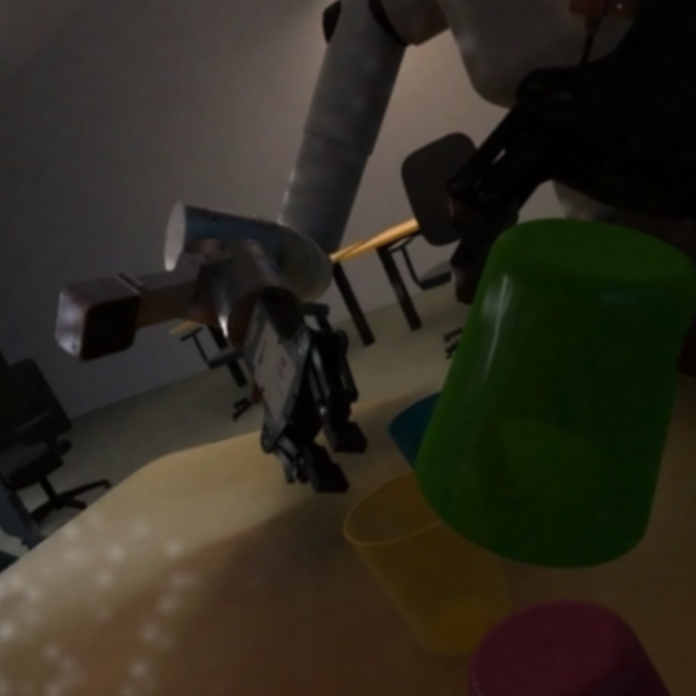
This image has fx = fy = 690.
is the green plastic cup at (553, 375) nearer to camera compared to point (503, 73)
yes
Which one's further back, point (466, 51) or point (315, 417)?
point (466, 51)
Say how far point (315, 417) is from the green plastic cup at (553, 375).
239 mm
